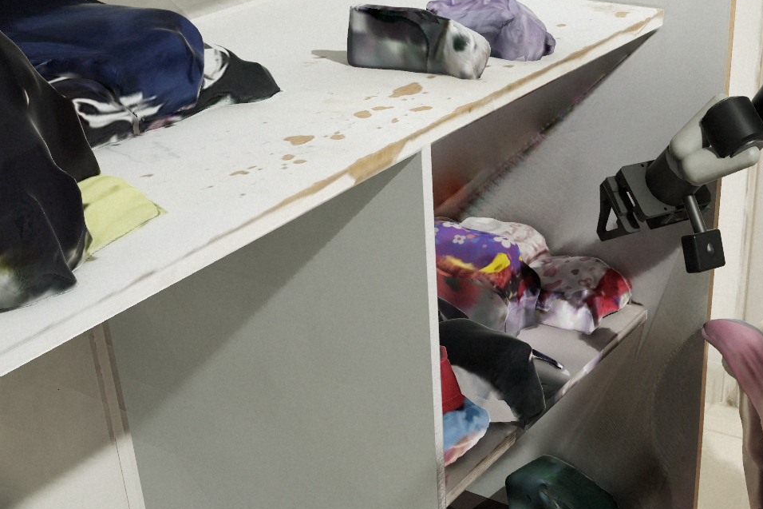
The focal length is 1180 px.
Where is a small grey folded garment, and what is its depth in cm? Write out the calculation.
Position in the image: (421, 46)
Edge pixels: (347, 33), (490, 49)
Span in the image = √((490 - 347)² + (49 - 33)²) = 144 px
Actual span ≈ 14.7 cm
Distance from the camera = focal length × actual span / span in the image = 1180 × 14.7 / 144 = 120.5 cm
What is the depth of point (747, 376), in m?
1.448
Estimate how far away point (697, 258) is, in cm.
126.9
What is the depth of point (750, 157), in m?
1.227
